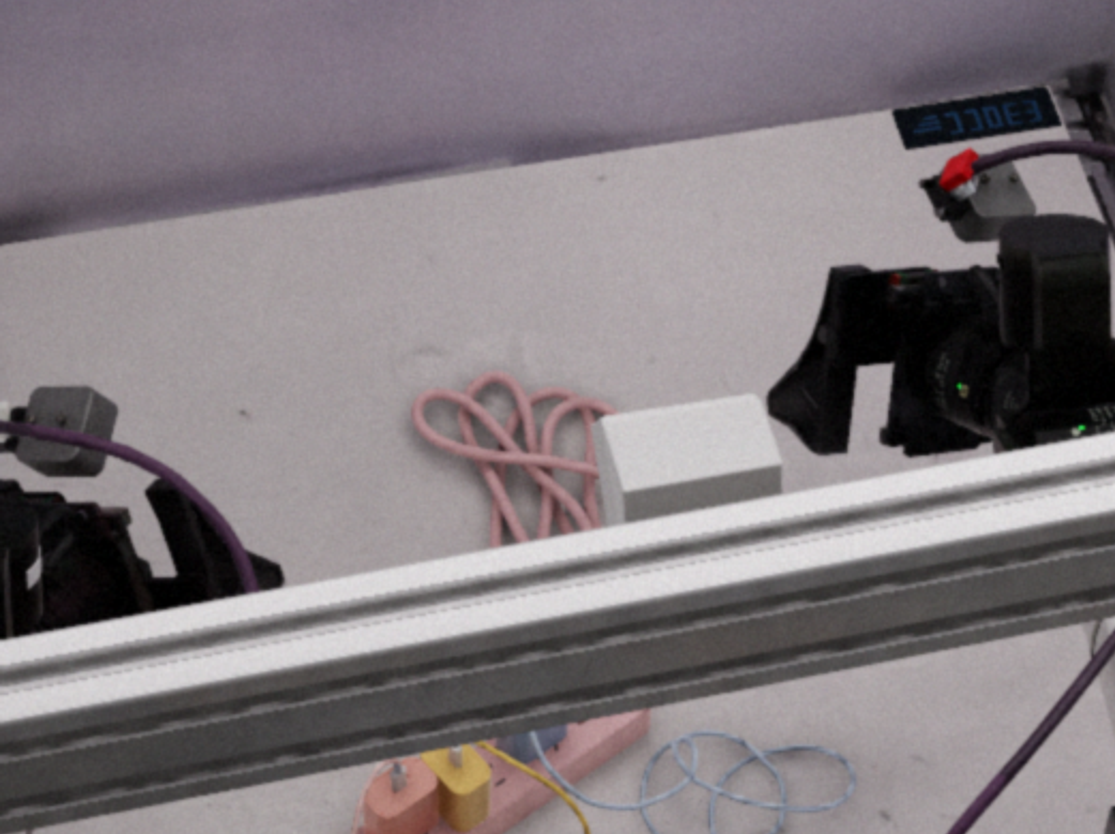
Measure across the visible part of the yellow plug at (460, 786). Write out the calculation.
True size ~ 3.3 cm
Edges: (438, 794), (490, 777)
Size in the image = sqrt((490 - 438)**2 + (794 - 777)**2) = 55 px
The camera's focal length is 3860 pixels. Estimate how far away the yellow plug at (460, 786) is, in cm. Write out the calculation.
Distance = focal length * true size / size in the image = 3860 * 3.3 / 55 = 231.6 cm
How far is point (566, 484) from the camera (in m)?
2.44
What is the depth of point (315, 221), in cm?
255.9
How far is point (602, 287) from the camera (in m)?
2.54
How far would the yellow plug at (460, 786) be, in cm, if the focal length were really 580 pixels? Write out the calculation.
Distance = focal length * true size / size in the image = 580 * 3.3 / 55 = 34.8 cm
